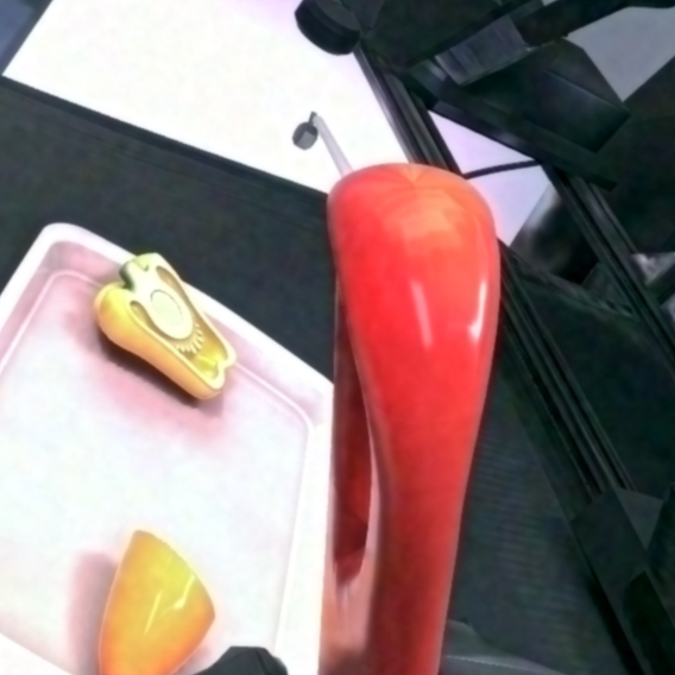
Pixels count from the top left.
Input: Range to the red knife at pixel (412,489)? (in mm) Number only.
Output: 55
Input: Kindly provide the distance between the yellow pepper at pixel (161,307) and point (96,649). (in mm) Number only.
Output: 146
Input: Tell me how far into the scene the yellow pepper at pixel (161,307) sits, measured from the camera. (in mm) Number only.
Output: 462
Input: What depth does the camera see point (508,111) at? (in mm) Number only.
Output: 897
Input: Point (48,593) further away than point (582,310)?
Output: no
Input: Along the viewing direction, how far away is point (46,159)? (in mm) Number only.
Output: 540
Input: Say the depth of point (96,649). (in mm) Number only.
Output: 360
